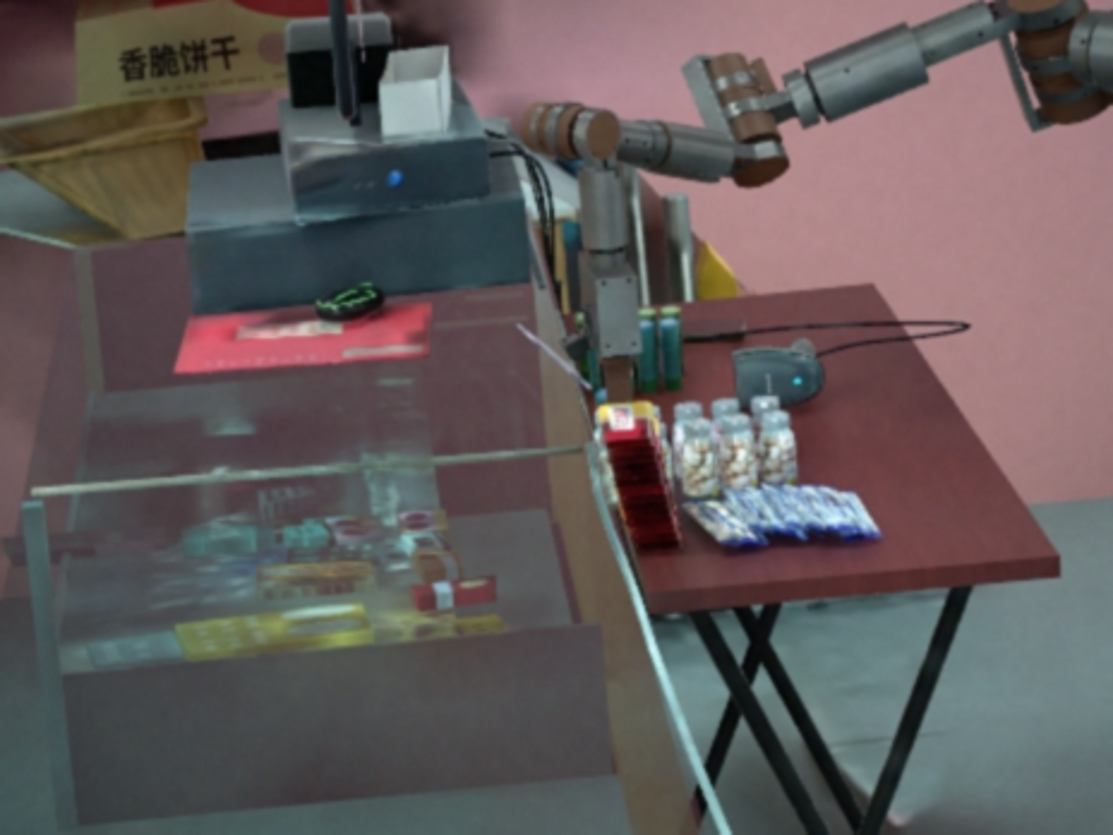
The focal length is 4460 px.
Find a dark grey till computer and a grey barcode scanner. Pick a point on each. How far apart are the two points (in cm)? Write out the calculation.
Dark grey till computer: pixel (404, 176), depth ≈ 515.7 cm
Grey barcode scanner: pixel (785, 370), depth ≈ 490.7 cm
Difference in the image plane ≈ 49.5 cm
Depth difference = 515.7 - 490.7 = 25.0 cm
Total distance = √(difference in the image plane² + depth difference²) = √(49.5² + 25.0²) = 55.5 cm
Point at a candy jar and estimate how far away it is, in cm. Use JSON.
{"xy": [706, 461], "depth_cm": 457.4}
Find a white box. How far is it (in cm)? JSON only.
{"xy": [408, 101], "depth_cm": 516.7}
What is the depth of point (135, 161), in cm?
630.3
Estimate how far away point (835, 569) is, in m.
4.324
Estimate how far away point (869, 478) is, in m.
4.634
